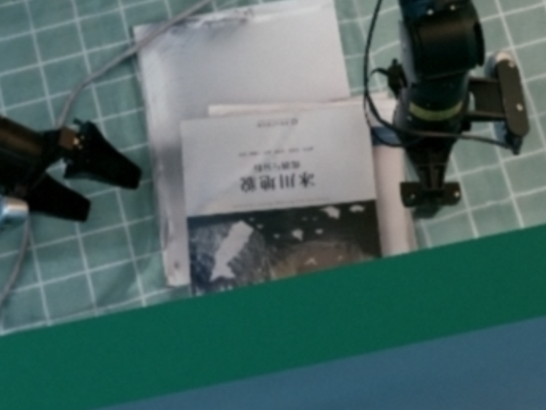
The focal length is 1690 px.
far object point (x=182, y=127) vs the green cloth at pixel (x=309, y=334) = point (x=182, y=127)
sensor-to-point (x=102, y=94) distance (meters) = 1.74
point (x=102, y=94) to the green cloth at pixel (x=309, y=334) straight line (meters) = 0.77
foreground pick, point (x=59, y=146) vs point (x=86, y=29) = point (x=59, y=146)
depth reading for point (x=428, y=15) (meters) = 1.42
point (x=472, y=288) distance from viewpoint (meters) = 1.02
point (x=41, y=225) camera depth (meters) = 1.70
